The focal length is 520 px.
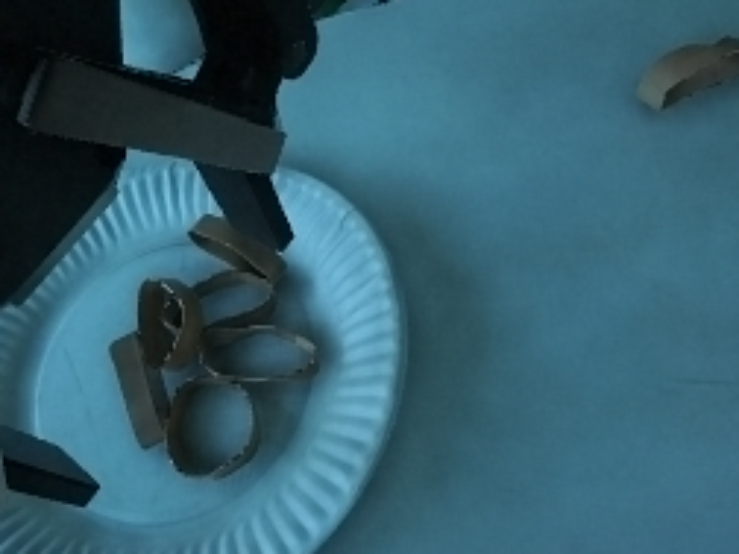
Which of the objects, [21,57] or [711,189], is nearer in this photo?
[21,57]

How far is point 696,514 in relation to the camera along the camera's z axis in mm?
184

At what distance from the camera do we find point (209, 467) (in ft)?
0.650

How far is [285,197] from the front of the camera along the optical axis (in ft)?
0.830

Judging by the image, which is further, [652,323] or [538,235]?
[538,235]

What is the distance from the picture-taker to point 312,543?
0.538 ft

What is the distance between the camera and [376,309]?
211 mm

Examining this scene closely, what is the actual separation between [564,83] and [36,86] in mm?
266

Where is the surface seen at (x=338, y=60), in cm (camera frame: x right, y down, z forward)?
(-2.4, -12.3, 32.2)

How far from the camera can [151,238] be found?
0.265 meters

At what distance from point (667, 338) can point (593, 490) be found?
65 millimetres

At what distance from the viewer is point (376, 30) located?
1.083 ft

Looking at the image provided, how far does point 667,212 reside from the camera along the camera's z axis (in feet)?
0.803

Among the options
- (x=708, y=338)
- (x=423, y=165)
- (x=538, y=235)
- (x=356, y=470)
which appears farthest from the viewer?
(x=423, y=165)

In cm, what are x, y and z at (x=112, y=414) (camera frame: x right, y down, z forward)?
(-11.8, 6.3, 21.3)

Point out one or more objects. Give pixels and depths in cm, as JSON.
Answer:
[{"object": "rubber band", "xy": [124, 356], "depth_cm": 20.9}]

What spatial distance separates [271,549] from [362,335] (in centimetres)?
8.7

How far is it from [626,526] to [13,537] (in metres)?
0.227
